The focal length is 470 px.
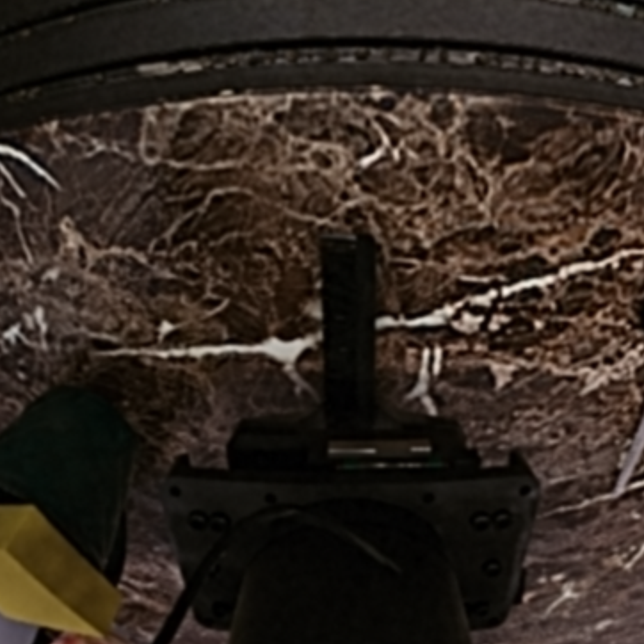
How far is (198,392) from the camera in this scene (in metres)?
0.233

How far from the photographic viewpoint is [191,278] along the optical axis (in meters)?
0.202

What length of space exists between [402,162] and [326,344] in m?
0.081

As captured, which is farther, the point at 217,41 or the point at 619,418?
the point at 619,418

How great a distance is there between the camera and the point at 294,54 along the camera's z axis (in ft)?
0.515

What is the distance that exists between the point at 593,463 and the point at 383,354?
152 millimetres

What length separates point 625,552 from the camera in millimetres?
285

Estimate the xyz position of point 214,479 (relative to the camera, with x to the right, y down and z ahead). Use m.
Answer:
(-0.028, 0.040, 0.114)

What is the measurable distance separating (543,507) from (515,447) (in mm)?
66

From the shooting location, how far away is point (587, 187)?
165mm

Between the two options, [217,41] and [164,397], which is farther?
[164,397]

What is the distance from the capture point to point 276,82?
6.28 inches

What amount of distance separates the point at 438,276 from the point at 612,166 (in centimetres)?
9.0

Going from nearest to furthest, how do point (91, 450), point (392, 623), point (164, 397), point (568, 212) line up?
1. point (392, 623)
2. point (568, 212)
3. point (91, 450)
4. point (164, 397)

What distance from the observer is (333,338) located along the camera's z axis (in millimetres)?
195

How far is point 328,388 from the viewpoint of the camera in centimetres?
20.9

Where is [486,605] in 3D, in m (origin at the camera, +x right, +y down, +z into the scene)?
(0.048, 0.088, 0.119)

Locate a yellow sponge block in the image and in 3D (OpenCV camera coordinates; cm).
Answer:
(20, 545), at (-12.2, 9.1, 14.7)

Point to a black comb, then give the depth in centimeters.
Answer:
(344, 269), 17.8 centimeters
